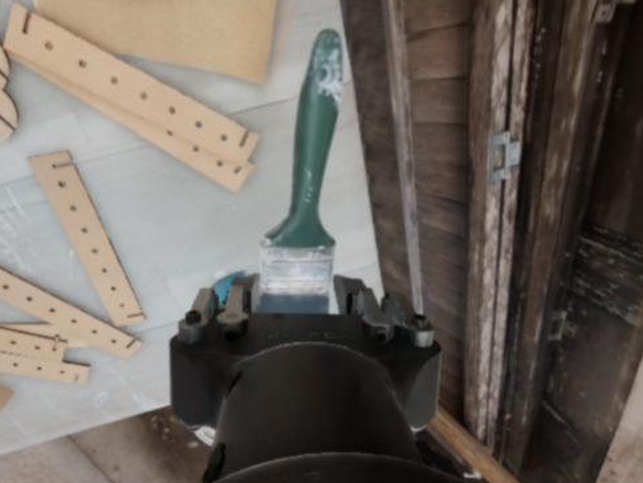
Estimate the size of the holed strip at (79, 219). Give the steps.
Physical size ≈ 19.7 cm
Opposite edges: (47, 154), (132, 323)
Apparent size = sqrt((132 - 47)^2 + (323 - 154)^2) = 189 px
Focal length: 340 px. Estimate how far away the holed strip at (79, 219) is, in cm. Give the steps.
Distance from the camera = focal length * physical size / apparent size = 340 * 19.7 / 189 = 35.4 cm
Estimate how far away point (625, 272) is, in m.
0.512
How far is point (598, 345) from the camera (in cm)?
59.5
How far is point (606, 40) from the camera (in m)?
0.418
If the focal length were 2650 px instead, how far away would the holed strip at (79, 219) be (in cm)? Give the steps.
Distance from the camera = focal length * physical size / apparent size = 2650 * 19.7 / 189 = 276.2 cm
